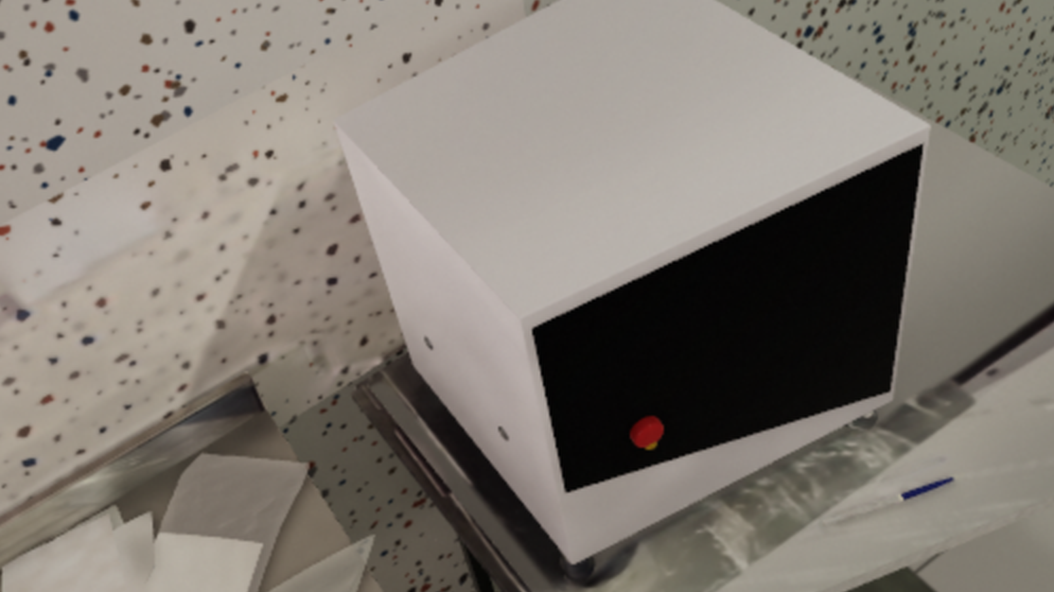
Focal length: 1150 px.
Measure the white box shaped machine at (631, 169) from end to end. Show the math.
Actual size ~ 67.0 cm
Endpoints: (545, 7), (784, 455)
Size in pixels = sqrt((784 - 545)**2 + (455 - 7)**2) = 508 px
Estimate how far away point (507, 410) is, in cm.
138.7
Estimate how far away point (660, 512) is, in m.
1.51
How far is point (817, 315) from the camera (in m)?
1.37
